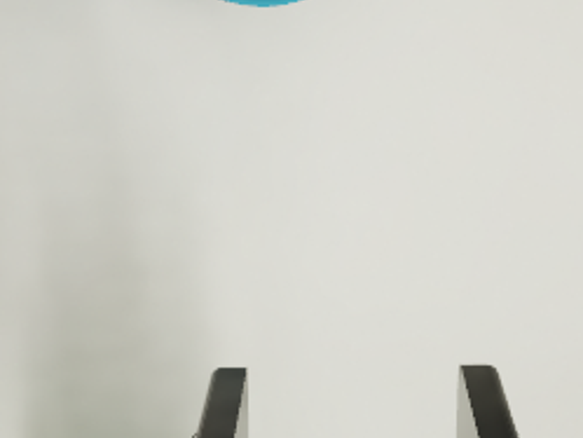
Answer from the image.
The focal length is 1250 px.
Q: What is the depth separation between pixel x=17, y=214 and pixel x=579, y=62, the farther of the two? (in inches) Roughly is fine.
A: 4in.
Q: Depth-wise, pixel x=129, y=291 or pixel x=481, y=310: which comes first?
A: I'd say pixel x=129, y=291.
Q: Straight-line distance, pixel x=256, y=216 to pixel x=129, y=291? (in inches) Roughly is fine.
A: It's about 2in.
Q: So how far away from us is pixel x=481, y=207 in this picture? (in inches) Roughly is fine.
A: 19in, roughly.
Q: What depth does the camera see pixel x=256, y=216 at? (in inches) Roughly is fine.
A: Depth: 17in.
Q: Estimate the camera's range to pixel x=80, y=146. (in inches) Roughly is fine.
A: Around 16in.
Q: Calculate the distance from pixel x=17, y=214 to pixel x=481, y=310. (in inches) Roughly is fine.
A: approx 8in
